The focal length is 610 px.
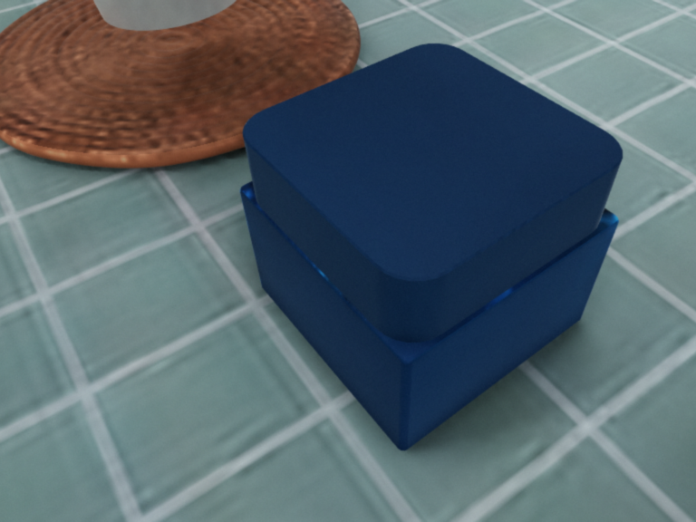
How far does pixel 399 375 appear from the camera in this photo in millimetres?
117

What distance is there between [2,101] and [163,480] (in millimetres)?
169

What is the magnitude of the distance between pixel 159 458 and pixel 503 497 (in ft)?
0.256

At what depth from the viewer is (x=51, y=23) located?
27.4 cm

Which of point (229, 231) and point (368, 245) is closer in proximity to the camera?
point (368, 245)

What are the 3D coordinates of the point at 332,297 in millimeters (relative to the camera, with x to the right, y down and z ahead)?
(-3, 8, 128)

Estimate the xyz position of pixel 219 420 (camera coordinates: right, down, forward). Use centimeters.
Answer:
(-3.1, 3.8, 14.7)

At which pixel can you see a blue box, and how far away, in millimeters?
(448, 232), 108 millimeters

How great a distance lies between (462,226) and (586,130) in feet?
0.133

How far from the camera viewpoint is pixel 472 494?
0.433 ft

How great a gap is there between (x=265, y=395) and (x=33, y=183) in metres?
0.121

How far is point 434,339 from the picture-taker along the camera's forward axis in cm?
11.5

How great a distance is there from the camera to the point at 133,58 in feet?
0.825

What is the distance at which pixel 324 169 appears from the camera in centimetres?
12.2

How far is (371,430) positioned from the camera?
0.471 ft

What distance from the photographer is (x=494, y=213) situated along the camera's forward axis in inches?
4.37

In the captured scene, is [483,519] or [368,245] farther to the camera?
[483,519]

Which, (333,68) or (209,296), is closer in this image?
(209,296)
